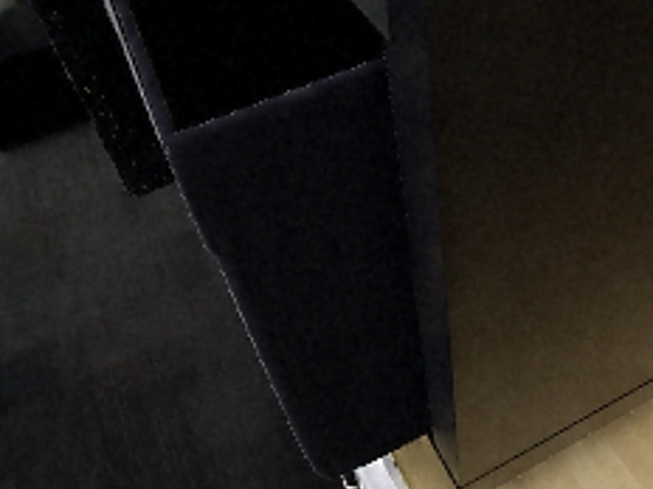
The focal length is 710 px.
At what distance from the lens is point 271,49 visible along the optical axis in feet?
2.012

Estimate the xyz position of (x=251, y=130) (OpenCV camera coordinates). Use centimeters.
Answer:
(-2.6, -4.2, 26.2)

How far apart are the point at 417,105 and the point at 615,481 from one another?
386mm

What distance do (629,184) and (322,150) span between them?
14.0 centimetres

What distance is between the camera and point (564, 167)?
0.278 meters

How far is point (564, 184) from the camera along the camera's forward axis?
0.286m

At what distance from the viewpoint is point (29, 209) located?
6.822 feet

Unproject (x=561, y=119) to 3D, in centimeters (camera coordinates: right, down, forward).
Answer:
(8.8, -4.7, 25.6)

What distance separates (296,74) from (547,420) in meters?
0.365

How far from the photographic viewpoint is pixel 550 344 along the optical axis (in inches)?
15.20

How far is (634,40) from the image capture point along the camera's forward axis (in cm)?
24.2

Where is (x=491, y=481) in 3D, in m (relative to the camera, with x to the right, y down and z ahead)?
(0.115, 0.162, 0.493)

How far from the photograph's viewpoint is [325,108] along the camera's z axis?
26.7 centimetres

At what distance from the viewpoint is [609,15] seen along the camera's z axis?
0.748ft

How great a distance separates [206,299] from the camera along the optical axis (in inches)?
69.78
